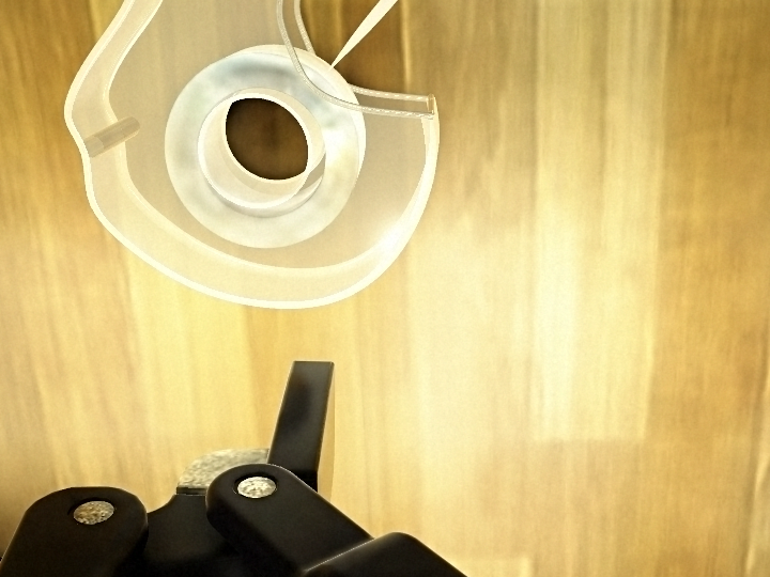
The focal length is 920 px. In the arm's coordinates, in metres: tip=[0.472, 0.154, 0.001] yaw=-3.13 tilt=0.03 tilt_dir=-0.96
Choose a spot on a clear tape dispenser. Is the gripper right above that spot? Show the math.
Clear tape dispenser: pixel (219, 213)
Spot straight below the gripper: (544, 300)
Offset right in the image ≈ -0.069 m
Offset up in the image ≈ 0.025 m
Image right, in the arm's axes = (cos(yaw), sin(yaw)) = (cos(-3.13), sin(-3.13)) = (-1.000, -0.012)
Image up, in the arm's axes = (-sin(yaw), cos(yaw)) = (0.012, -1.000)
Move = offset right × image right + offset up × image up = -0.069 × (-1.000, -0.012) + 0.025 × (0.012, -1.000) = (0.069, -0.024) m
Goal = tip + move = (0.472, 0.154) + (0.069, -0.024) = (0.541, 0.130) m
Distance to move = √(0.069² + (-0.024)²) = 0.073 m
Lined up (within 0.02 m)? 0.073 ≥ 0.02, so no
